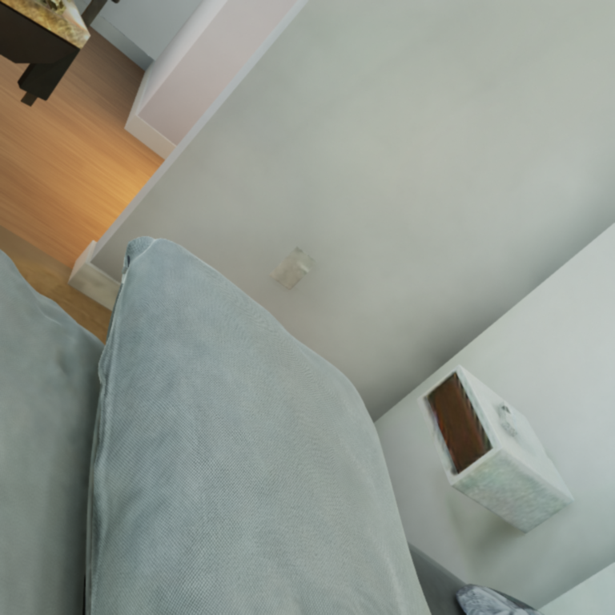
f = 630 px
### Compute the depth of point column 366, row 93 in camera coordinates. [feet] Round it. Answer in JSON.
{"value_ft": 5}

### how far is point column 452, row 585 from point column 459, row 30 in real life
[feet] Round it. Answer in JSON.
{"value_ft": 4}

### What distance is point column 301, row 134 from the camera at, in feet? Round it. Answer in JSON.
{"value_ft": 5}

### Quick sanity check: point column 380, row 475 more than 2.9 feet out from the camera? Answer in JSON.
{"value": false}

### Who's closer to the camera, point column 512, row 471 or point column 174, row 500? Answer in JSON.
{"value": "point column 174, row 500"}

### How far from point column 512, row 471 is point column 174, row 500, in feet? Round it. Answer in JSON.
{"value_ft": 4}

### For the log: distance between point column 301, row 134 and point column 380, row 475, in feet? Round it. Answer in JSON.
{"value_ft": 4}

